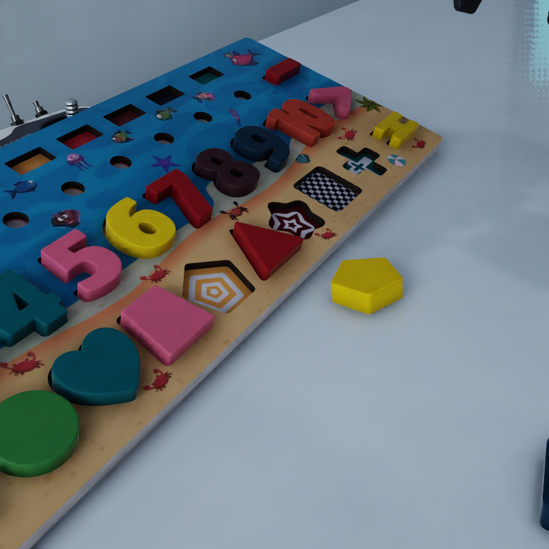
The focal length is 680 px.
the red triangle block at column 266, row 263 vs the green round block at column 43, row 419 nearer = green round block
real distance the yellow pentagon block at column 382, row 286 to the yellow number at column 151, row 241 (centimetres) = 11
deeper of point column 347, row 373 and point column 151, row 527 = point column 347, row 373
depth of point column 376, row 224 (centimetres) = 41
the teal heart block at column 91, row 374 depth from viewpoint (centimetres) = 27
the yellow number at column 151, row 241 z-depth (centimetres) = 34
